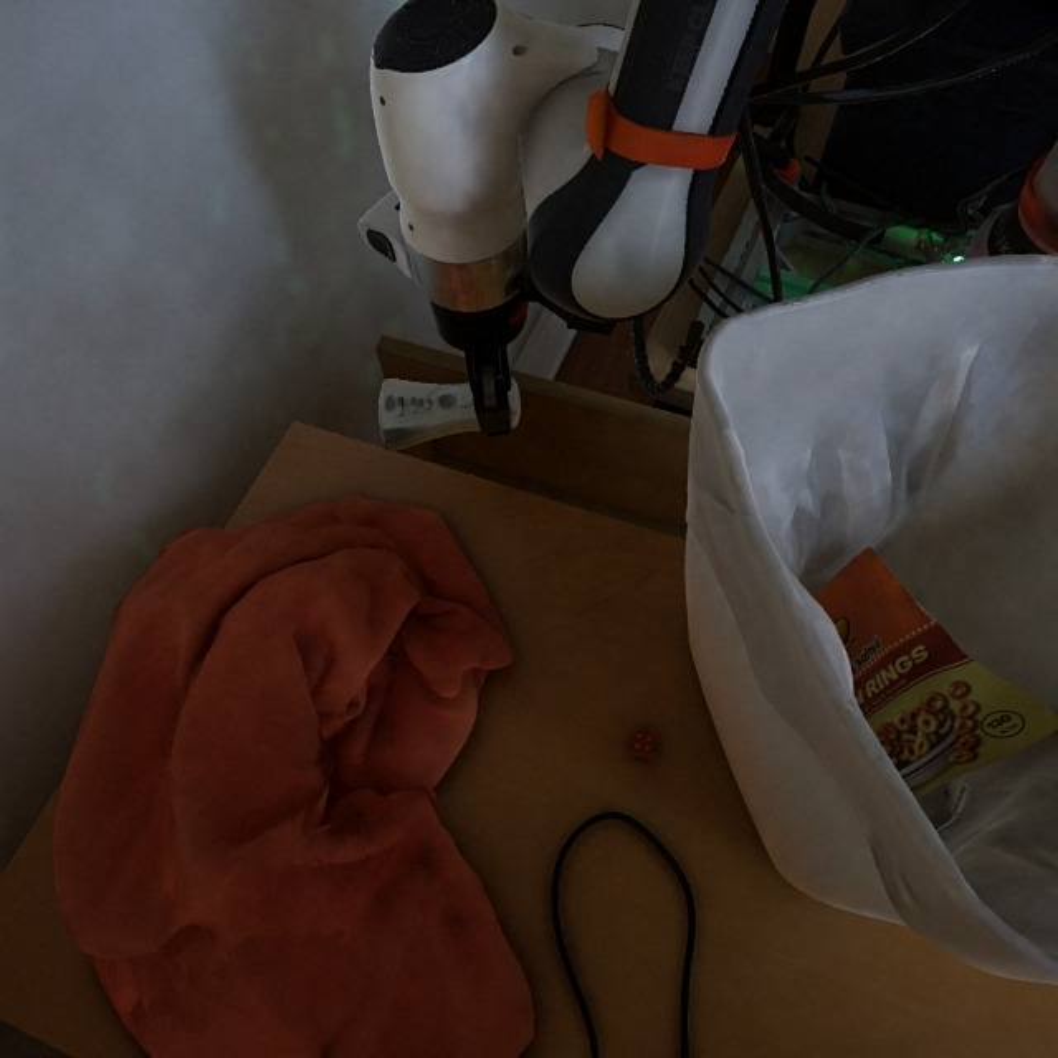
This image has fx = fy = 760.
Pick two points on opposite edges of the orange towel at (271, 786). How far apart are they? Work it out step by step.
Actual span ≈ 22.1 cm
Edges: (59, 799), (442, 776)
Span in pixels = √((442 - 59)² + (799 - 776)²) = 384 px
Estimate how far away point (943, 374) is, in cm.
36.7
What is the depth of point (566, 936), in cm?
47.5
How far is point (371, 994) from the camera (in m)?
0.418
